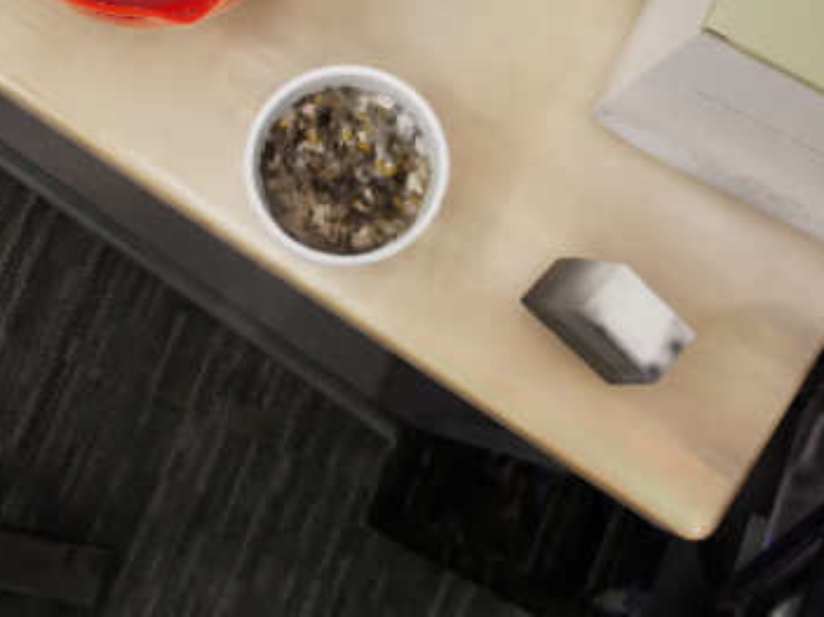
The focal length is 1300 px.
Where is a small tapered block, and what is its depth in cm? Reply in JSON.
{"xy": [627, 329], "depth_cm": 49.3}
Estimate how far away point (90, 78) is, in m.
0.573
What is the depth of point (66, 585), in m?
1.469
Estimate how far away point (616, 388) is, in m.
0.558
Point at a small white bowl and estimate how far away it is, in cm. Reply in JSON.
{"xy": [395, 87], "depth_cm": 51.9}
